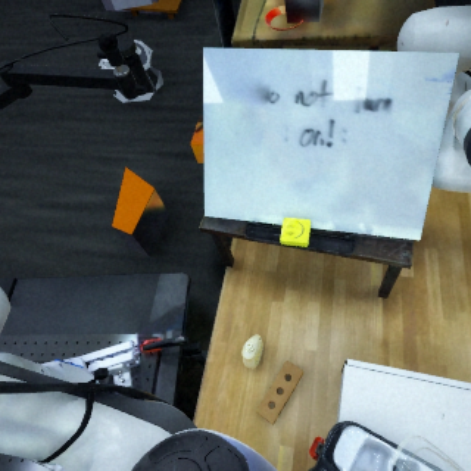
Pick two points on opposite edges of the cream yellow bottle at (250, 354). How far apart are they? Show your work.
True span ~ 6.6 cm
Edge pixels: (247, 366), (258, 334)
Span in pixels = sqrt((258 - 247)**2 + (366 - 334)**2) = 34 px
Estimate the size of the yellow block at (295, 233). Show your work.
True span ~ 5.5 cm
Edge pixels: (294, 247), (297, 218)
Span in pixels = sqrt((297 - 294)**2 + (247 - 218)**2) = 29 px
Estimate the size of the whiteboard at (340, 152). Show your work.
True span ~ 39.9 cm
Edge pixels: (204, 150), (438, 155)
Span in pixels = sqrt((438 - 204)**2 + (155 - 150)**2) = 234 px
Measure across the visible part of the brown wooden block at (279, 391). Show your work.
True span ~ 11.5 cm
Edge pixels: (264, 417), (295, 366)
Span in pixels = sqrt((295 - 264)**2 + (417 - 366)**2) = 60 px
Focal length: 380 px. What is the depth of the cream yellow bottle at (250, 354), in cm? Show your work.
Depth = focal length * true span / span in pixels = 380 * 6.6 / 34 = 73.8 cm
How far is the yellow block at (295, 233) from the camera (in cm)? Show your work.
Depth = focal length * true span / span in pixels = 380 * 5.5 / 29 = 72.1 cm
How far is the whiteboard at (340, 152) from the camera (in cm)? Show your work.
Depth = focal length * true span / span in pixels = 380 * 39.9 / 234 = 64.8 cm
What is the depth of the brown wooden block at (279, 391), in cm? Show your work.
Depth = focal length * true span / span in pixels = 380 * 11.5 / 60 = 72.8 cm
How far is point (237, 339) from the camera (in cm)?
83.7
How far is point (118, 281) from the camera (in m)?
0.94
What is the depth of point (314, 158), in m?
0.67
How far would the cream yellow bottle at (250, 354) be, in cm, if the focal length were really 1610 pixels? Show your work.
Depth = focal length * true span / span in pixels = 1610 * 6.6 / 34 = 312.5 cm
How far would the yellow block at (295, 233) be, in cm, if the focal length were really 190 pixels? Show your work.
Depth = focal length * true span / span in pixels = 190 * 5.5 / 29 = 36.0 cm
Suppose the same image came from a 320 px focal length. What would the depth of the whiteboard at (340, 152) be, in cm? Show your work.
Depth = focal length * true span / span in pixels = 320 * 39.9 / 234 = 54.6 cm
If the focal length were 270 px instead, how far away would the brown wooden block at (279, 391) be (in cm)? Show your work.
Depth = focal length * true span / span in pixels = 270 * 11.5 / 60 = 51.8 cm
